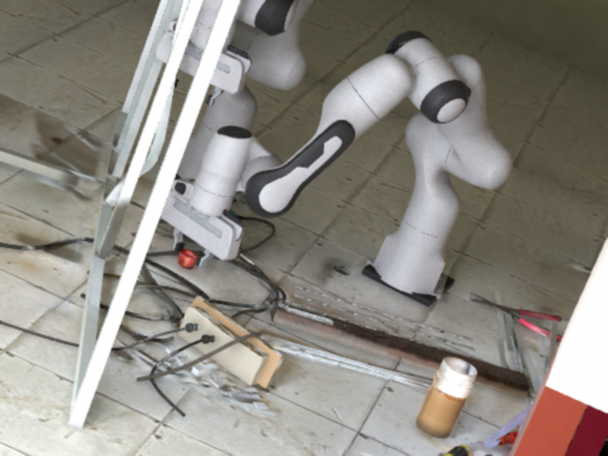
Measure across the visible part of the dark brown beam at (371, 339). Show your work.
True size: about 57.0 cm
Edges: (271, 309), (529, 388)
Size in pixels = sqrt((529 - 271)^2 + (388 - 309)^2) = 270 px
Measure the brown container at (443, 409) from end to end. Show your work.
True size: about 15.5 cm
Edges: (429, 434), (463, 361)
Size in pixels = sqrt((463 - 429)^2 + (434 - 361)^2) = 81 px
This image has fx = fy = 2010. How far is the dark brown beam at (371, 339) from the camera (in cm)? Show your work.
Distance from the camera = focal length * true size / size in pixels = 2010 * 57.0 / 270 = 424.3 cm
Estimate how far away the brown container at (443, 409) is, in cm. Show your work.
Distance from the camera = focal length * true size / size in pixels = 2010 * 15.5 / 81 = 384.6 cm
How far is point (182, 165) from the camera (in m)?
4.61
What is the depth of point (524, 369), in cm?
430.0
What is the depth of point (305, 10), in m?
4.56
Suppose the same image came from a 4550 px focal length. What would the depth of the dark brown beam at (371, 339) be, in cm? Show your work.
Distance from the camera = focal length * true size / size in pixels = 4550 * 57.0 / 270 = 960.6 cm
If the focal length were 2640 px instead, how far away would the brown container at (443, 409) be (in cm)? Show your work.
Distance from the camera = focal length * true size / size in pixels = 2640 * 15.5 / 81 = 505.2 cm
